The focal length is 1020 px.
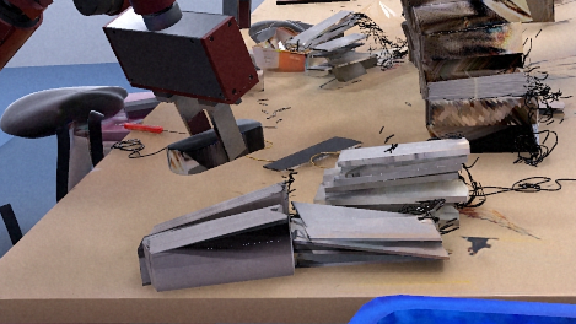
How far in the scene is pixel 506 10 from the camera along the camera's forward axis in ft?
4.38

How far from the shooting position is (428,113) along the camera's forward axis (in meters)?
1.21

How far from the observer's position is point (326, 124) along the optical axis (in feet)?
4.48

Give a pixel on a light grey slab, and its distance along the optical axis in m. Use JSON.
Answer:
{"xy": [414, 147], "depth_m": 1.027}

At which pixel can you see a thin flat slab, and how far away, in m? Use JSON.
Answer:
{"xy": [435, 253], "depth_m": 0.902}

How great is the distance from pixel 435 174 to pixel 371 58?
0.65 metres

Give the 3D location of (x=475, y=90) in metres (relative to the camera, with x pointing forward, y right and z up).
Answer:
(1.215, 0.224, 0.085)

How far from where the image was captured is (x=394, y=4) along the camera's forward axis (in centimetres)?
214.9

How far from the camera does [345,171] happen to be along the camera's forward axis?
1033 millimetres

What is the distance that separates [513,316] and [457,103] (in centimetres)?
61.3

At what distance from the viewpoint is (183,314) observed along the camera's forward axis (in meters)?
0.91

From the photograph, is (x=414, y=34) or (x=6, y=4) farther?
(x=414, y=34)

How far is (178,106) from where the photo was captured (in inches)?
41.56

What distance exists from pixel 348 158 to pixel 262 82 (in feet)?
1.78

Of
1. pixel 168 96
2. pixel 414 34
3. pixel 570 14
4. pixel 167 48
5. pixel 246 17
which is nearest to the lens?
pixel 167 48

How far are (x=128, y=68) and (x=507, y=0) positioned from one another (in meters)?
0.54

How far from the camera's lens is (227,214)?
3.135 feet

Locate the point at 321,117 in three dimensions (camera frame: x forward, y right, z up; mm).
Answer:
(1400, 45, 61)

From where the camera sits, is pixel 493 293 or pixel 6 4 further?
pixel 6 4
